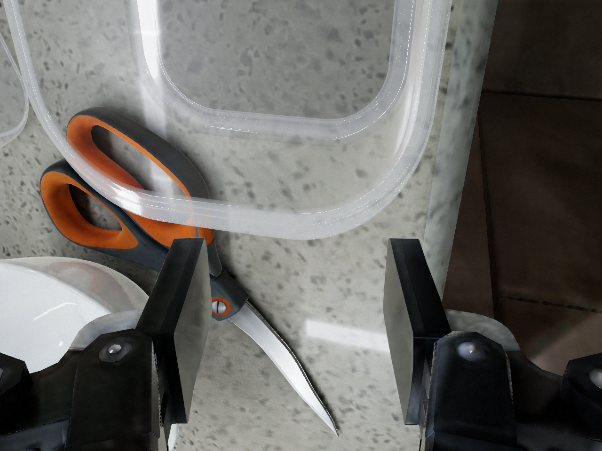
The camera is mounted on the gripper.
the spot at pixel (336, 254) minus the spot at pixel (526, 432) depth (millimeters) = 163
the spot at pixel (508, 35) minus the spot at pixel (348, 320) depth (millimeters) = 702
the spot at pixel (296, 336) camera distance (millimeters) = 274
